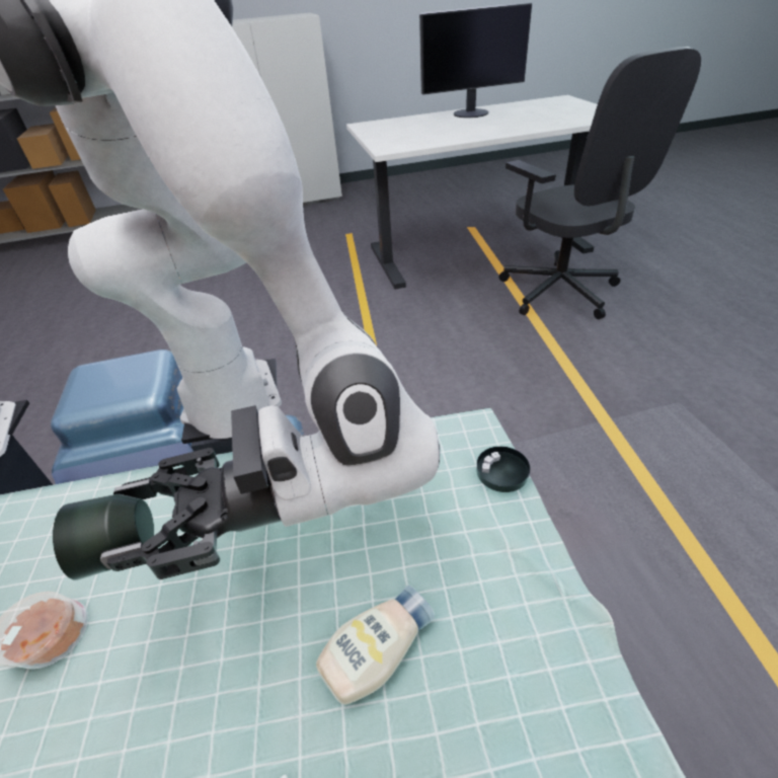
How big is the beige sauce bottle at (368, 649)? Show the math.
Actual size ~ 11.8 cm
Edges: (325, 683), (412, 617)
Apparent size = sqrt((412 - 325)**2 + (683 - 617)**2) = 109 px
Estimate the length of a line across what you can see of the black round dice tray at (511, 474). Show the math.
Actual size ~ 8.5 cm
Edges: (476, 469), (529, 469)
Apparent size = 529 - 476 = 53 px
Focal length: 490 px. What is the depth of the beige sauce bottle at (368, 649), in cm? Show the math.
Distance from the camera = focal length * actual size / apparent size = 490 * 11.8 / 109 = 53.0 cm
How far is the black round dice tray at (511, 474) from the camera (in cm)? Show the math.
Distance from the camera = focal length * actual size / apparent size = 490 * 8.5 / 53 = 78.6 cm
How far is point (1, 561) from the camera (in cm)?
71.4
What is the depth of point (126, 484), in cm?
52.4
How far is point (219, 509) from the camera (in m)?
0.488
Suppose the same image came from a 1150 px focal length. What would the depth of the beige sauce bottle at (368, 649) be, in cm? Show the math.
Distance from the camera = focal length * actual size / apparent size = 1150 * 11.8 / 109 = 124.5 cm
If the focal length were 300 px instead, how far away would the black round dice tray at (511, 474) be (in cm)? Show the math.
Distance from the camera = focal length * actual size / apparent size = 300 * 8.5 / 53 = 48.1 cm
